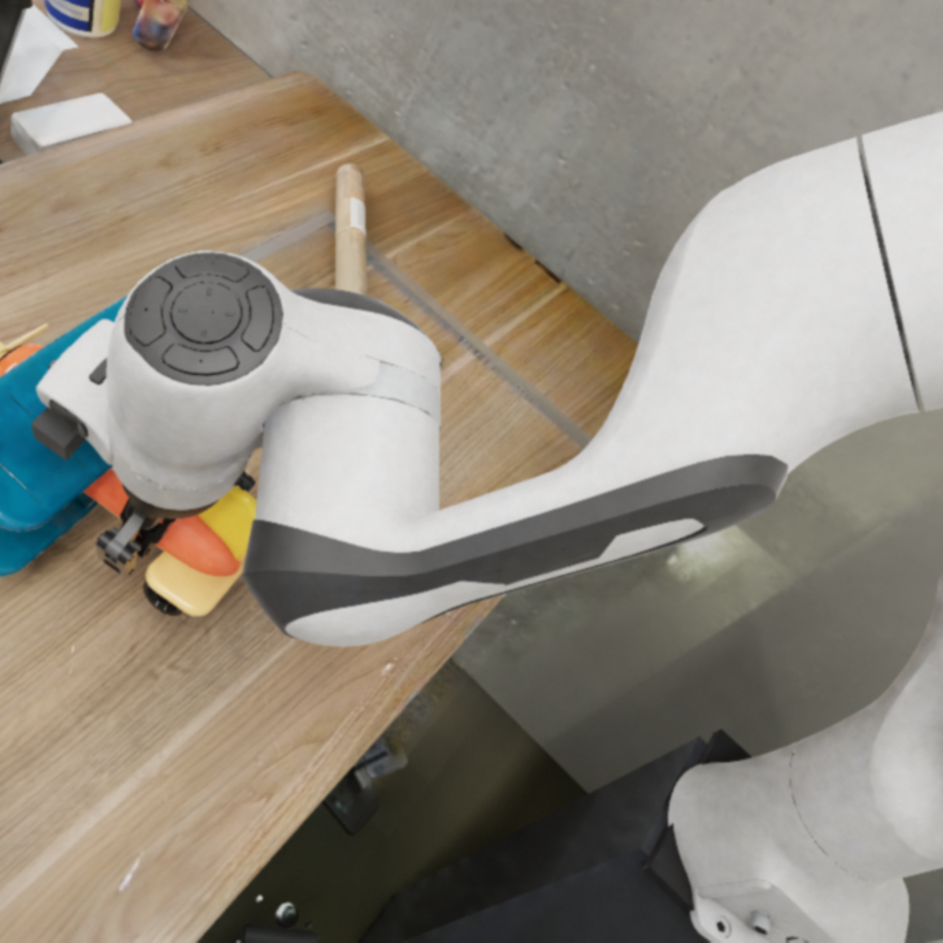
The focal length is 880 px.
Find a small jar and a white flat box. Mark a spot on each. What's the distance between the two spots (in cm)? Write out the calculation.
Small jar: at (159, 28), depth ≈ 126.7 cm
White flat box: at (101, 111), depth ≈ 112.3 cm
Gap across the image ≈ 17.5 cm
Depth gap = 126.7 - 112.3 = 14.4 cm
Total distance = √(gap across the image² + depth gap²) = √(17.5² + 14.4²) = 22.7 cm
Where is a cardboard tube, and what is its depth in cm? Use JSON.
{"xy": [349, 225], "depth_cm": 109.1}
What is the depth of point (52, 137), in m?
1.064
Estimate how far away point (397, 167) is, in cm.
126.0
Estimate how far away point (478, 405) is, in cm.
102.7
